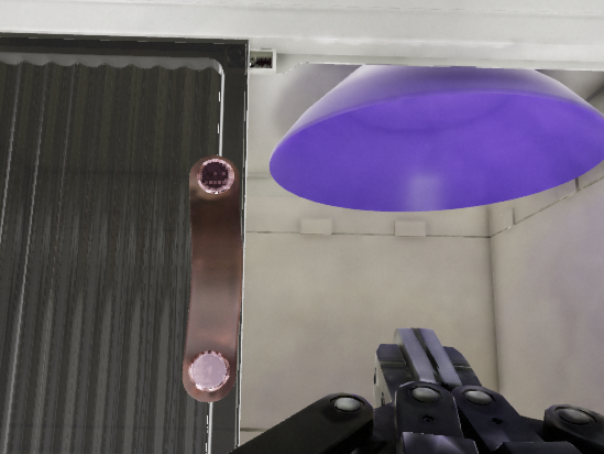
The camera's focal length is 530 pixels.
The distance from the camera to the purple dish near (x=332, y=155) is 40 cm.
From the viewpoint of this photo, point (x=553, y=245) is 40 cm away.
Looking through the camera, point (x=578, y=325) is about 37 cm away.
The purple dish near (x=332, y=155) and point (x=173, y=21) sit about 19 cm from each other.
